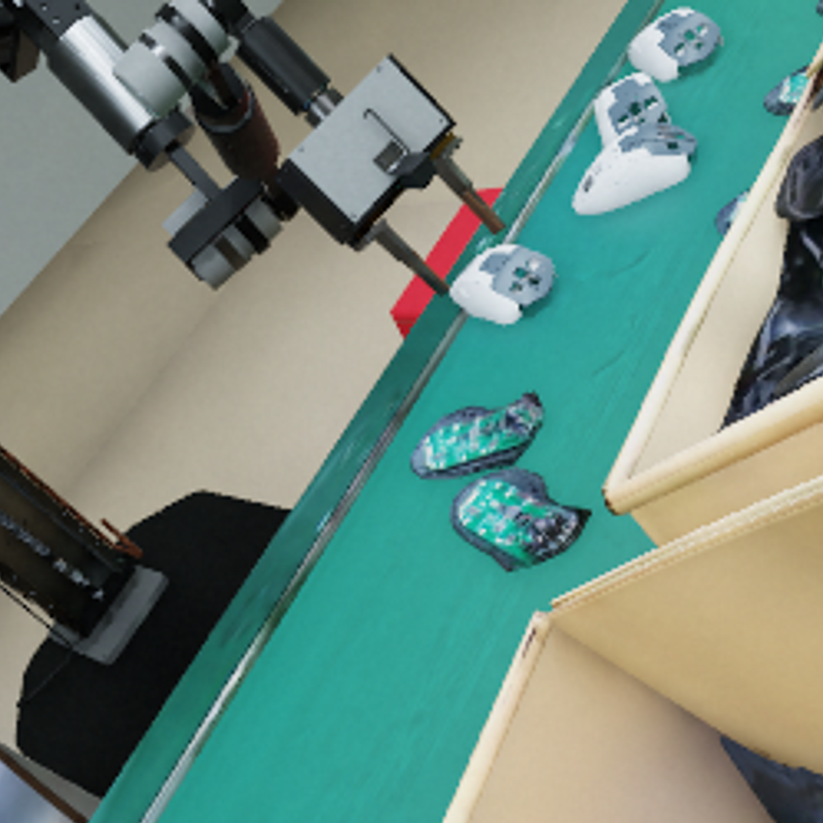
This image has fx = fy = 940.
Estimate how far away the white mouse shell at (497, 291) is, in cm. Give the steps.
Real size ≈ 8.0 cm
Opposite edges: (473, 316), (538, 251)
Apparent size = √((538 - 473)² + (316 - 251)²) = 92 px
Depth = focal length · real size / apparent size = 940 · 8.0 / 92 = 81.7 cm
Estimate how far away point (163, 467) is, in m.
2.401
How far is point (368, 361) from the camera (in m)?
2.244
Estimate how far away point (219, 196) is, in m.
1.069
